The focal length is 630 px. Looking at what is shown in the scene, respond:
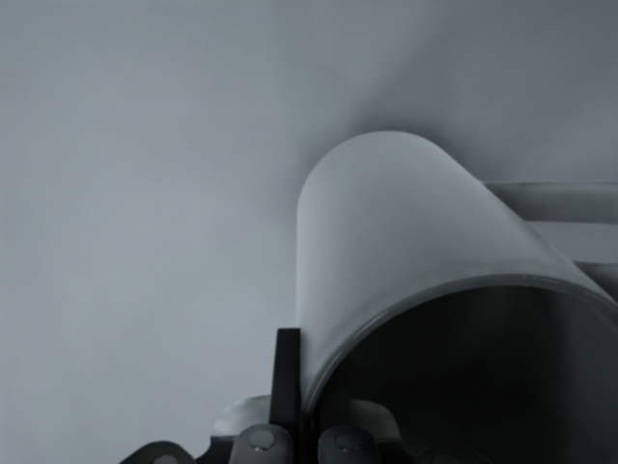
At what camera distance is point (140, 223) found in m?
0.280

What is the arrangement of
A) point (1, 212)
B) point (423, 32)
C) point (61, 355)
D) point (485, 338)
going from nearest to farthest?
point (485, 338), point (423, 32), point (1, 212), point (61, 355)

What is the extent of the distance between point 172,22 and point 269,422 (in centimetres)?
17.0

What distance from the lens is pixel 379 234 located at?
0.158 m

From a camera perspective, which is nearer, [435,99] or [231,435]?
[231,435]

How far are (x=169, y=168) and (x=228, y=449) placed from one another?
16.1 cm

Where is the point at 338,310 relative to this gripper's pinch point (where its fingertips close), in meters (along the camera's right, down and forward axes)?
(0.007, -0.017, -0.029)

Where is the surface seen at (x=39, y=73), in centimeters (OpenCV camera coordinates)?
(-10.7, -6.3, 25.0)

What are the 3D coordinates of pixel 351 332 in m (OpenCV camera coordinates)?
(0.009, 0.021, 0.132)

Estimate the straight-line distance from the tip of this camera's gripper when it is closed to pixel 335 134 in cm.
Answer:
12.2

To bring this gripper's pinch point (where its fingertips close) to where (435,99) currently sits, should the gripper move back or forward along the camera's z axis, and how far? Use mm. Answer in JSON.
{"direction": "forward", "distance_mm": 91}

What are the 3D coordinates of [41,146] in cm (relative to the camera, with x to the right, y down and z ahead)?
(-11.1, -3.6, 26.2)

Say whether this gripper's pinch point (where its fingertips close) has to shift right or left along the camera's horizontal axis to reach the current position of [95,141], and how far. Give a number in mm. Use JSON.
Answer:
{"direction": "left", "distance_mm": 88}

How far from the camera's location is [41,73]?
250mm

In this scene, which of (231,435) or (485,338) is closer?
(231,435)

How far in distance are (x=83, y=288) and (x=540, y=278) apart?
0.224 metres

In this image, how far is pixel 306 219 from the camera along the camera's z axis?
21.4 cm

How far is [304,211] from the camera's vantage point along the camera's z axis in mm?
224

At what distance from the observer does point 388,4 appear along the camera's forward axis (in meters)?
0.246

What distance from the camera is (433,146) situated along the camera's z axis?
0.761ft

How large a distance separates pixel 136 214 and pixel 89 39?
7.5 centimetres

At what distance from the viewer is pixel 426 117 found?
0.873 feet

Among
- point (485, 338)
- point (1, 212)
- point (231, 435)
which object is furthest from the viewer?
point (1, 212)

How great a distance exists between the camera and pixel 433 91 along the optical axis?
26.1cm

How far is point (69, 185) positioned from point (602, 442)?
22.1 centimetres

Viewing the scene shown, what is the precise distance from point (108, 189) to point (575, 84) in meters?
0.202

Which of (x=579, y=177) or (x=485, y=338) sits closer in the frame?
(x=485, y=338)
